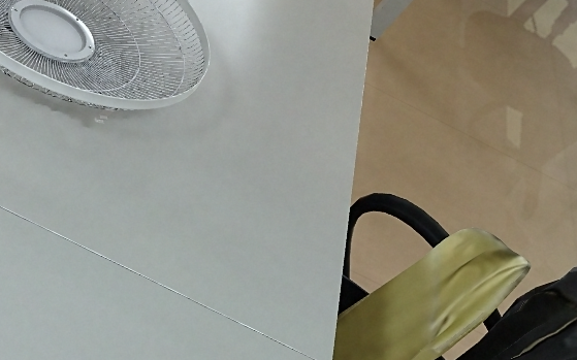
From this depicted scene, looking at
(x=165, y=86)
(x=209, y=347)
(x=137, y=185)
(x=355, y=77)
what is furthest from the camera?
(x=355, y=77)

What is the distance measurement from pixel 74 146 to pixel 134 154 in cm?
9.6

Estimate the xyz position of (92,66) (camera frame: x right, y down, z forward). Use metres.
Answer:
(-0.284, -0.164, 2.449)

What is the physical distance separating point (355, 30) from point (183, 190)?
28.02 inches

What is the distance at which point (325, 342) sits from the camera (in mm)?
2258

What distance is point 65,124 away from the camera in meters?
2.324

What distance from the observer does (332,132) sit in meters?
2.661

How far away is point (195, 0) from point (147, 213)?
1.926ft

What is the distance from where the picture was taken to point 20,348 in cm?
196.2

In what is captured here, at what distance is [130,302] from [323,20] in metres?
0.944

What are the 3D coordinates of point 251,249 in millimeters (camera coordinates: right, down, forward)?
(-51, 94, 2328)

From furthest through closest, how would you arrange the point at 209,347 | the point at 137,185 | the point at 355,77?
the point at 355,77 > the point at 137,185 > the point at 209,347

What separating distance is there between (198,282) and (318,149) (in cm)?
45.7

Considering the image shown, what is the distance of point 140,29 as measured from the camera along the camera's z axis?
2601 millimetres

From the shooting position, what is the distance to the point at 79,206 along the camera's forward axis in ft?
7.242

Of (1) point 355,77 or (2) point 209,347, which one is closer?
(2) point 209,347

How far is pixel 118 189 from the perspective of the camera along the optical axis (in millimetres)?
2276

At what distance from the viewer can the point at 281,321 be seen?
2244mm

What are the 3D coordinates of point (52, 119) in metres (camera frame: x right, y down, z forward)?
(-0.323, -0.083, 2.317)

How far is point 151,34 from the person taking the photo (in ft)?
8.547

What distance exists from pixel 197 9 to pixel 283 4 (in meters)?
0.211

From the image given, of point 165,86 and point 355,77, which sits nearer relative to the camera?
point 165,86
